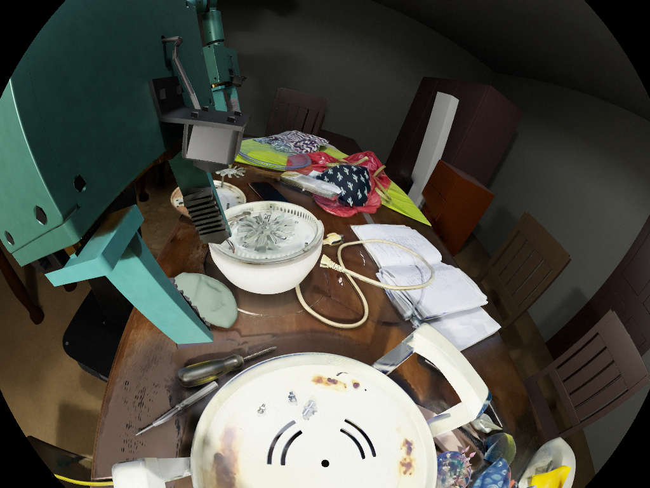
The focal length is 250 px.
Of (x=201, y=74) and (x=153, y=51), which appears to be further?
(x=201, y=74)

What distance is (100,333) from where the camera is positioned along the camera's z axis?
0.485 m

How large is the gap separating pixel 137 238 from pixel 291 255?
279 millimetres

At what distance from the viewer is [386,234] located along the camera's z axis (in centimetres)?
65.0

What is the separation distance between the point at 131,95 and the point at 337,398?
13.38 inches

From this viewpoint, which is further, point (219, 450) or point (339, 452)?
point (339, 452)

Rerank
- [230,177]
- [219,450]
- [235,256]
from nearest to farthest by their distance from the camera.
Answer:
[219,450] → [235,256] → [230,177]

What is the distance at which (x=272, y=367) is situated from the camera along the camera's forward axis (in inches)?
10.99

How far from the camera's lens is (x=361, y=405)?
270mm

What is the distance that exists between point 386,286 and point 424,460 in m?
0.275

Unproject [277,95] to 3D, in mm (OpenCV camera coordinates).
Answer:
(-361, -1115, 1591)

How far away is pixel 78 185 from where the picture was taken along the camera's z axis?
3.5 cm

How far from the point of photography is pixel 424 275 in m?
0.540

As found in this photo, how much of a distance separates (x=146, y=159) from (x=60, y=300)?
154.2cm

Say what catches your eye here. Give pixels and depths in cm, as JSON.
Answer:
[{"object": "yellow black screwdriver", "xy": [205, 374], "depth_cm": 24.2}, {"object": "cream power cord", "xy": [324, 262], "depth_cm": 39.8}, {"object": "big cream round disc", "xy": [344, 394], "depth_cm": 27.9}]

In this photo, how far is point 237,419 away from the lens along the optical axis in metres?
0.213

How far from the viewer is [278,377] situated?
0.273 meters

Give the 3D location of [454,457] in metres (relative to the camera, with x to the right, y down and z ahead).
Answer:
(0.173, 0.286, 0.207)
